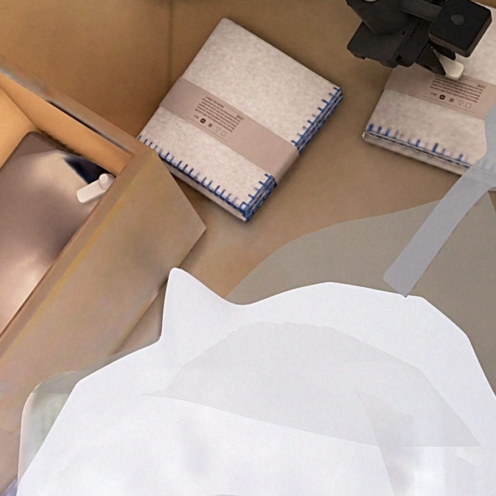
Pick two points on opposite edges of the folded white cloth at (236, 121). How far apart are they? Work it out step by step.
Real size: about 17.9 cm
Edges: (190, 185), (285, 54)
Size in the image = sqrt((285 - 190)^2 + (185 - 54)^2) = 162 px
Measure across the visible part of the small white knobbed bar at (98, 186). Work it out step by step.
Real size: about 4.6 cm
Edges: (78, 200), (114, 177)
Size in the image = sqrt((114 - 78)^2 + (200 - 177)^2) = 43 px
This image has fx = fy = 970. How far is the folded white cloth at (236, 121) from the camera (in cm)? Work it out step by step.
Depth = focal length * real size / size in the image = 970 * 17.9 / 162 = 107.2 cm
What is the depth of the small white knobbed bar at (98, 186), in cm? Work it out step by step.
Depth = focal length * real size / size in the image = 970 * 4.6 / 43 = 103.8 cm
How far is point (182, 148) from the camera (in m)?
1.09
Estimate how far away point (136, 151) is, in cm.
90.2
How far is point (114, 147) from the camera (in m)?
0.92
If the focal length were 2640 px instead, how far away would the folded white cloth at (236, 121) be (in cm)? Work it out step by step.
Depth = focal length * real size / size in the image = 2640 * 17.9 / 162 = 291.7 cm
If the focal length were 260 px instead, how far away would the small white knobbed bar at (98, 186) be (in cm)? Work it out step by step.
Depth = focal length * real size / size in the image = 260 * 4.6 / 43 = 27.8 cm
